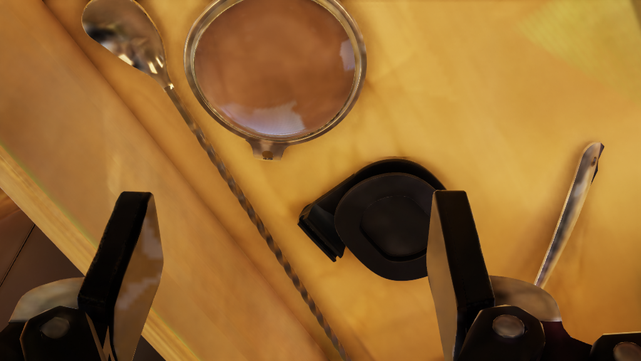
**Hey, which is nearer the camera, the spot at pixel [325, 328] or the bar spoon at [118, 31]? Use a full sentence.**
Between the spot at pixel [325, 328] and the bar spoon at [118, 31], the one closer to the camera is the bar spoon at [118, 31].

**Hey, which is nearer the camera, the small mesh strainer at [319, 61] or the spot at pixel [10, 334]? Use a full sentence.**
Between the small mesh strainer at [319, 61] and the spot at pixel [10, 334], the one closer to the camera is the spot at pixel [10, 334].

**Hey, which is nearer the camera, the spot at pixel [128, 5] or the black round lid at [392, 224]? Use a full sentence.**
Between the spot at pixel [128, 5] and the black round lid at [392, 224], the one closer to the camera is the spot at pixel [128, 5].

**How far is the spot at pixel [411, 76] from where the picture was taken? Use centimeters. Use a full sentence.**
In camera coordinates, the spot at pixel [411, 76] has a depth of 33.0 centimeters.

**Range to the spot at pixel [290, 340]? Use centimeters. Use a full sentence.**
From the viewpoint of this photo, the spot at pixel [290, 340] is 39.6 centimeters away.

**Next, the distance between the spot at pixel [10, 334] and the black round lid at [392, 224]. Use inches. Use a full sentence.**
The distance from the spot at pixel [10, 334] to the black round lid at [392, 224] is 9.6 inches.

